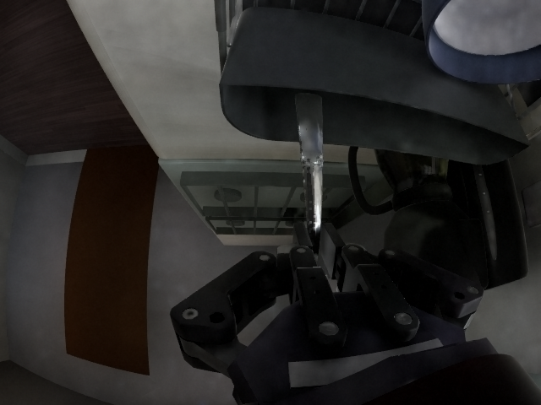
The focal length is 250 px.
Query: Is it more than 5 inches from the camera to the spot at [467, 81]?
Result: yes
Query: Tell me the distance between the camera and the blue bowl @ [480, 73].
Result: around 6.3 inches
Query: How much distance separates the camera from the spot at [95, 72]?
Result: around 47.4 inches
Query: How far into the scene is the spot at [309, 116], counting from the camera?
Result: around 6.5 inches
